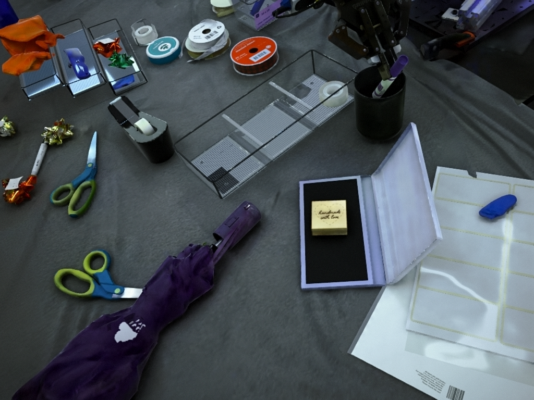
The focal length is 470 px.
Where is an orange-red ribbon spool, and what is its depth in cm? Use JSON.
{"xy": [261, 48], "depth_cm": 98.6}
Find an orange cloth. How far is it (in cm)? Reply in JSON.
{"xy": [27, 45], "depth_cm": 103.2}
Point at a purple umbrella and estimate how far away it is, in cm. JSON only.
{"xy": [110, 339], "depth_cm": 60.1}
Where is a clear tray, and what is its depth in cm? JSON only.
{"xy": [232, 144], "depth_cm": 86.1}
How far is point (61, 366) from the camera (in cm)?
57.2
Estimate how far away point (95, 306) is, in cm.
70.9
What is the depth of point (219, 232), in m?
0.703
